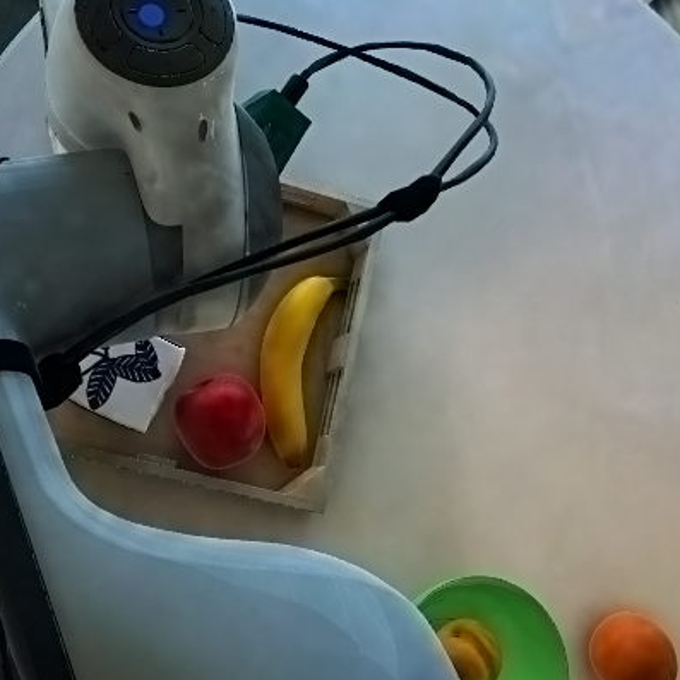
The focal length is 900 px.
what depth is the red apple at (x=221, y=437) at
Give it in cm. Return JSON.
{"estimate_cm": 74}
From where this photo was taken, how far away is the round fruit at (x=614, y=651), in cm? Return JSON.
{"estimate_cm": 82}
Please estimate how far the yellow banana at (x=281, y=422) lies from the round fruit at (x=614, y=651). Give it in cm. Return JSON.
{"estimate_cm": 35}
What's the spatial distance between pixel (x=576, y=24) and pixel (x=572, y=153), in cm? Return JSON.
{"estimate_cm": 15}
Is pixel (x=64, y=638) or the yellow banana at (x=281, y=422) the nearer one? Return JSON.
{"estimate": "pixel (x=64, y=638)"}
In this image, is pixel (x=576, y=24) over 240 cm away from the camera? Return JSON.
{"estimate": false}
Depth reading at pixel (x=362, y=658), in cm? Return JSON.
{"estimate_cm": 29}
